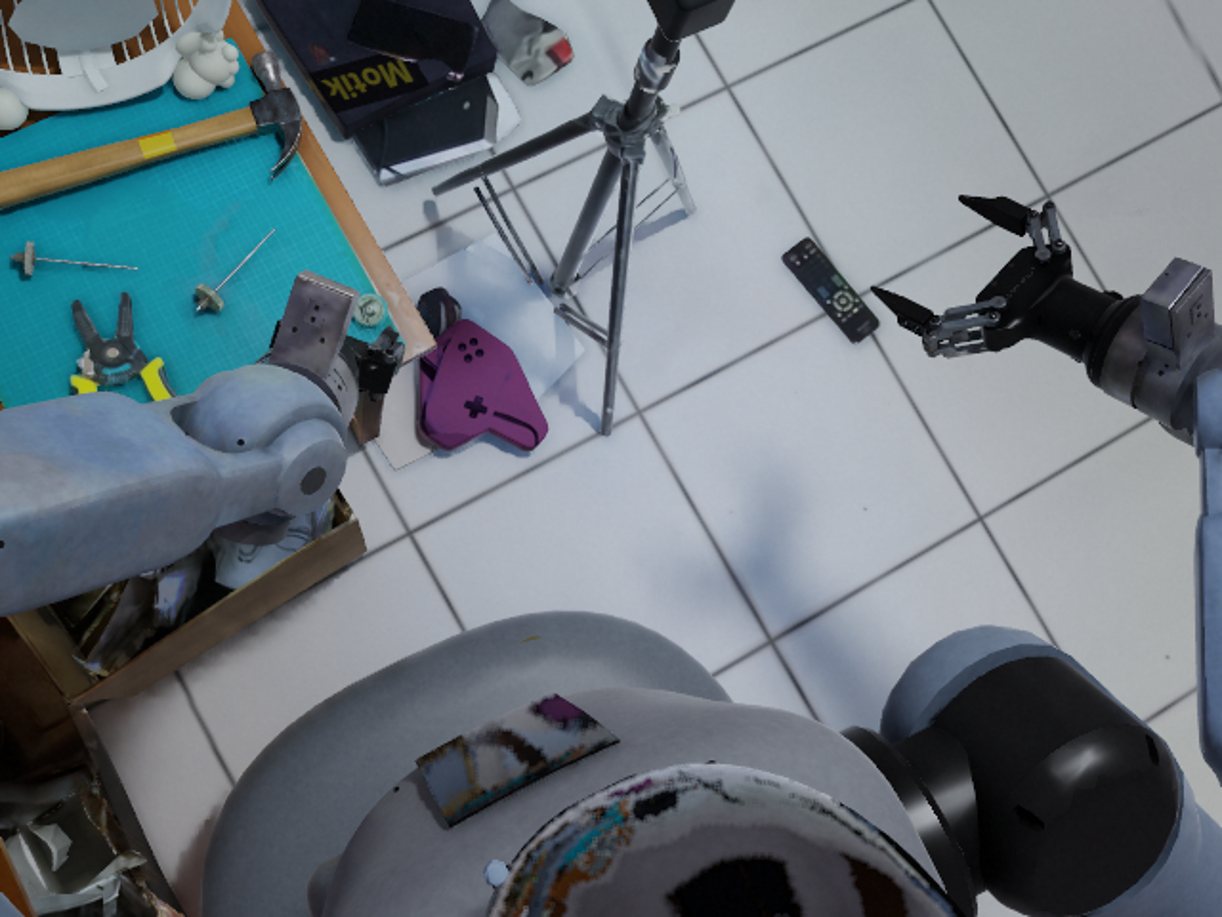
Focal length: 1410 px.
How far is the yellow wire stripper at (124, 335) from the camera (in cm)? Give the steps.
Real span ≈ 7.6 cm
Endpoints: (124, 292), (124, 383)
Span in pixels = 383 - 292 = 91 px
Depth = focal length × real span / span in pixels = 1410 × 7.6 / 91 = 117.8 cm
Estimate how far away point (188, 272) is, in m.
1.164
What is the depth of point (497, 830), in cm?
55.1
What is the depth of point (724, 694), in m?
1.381
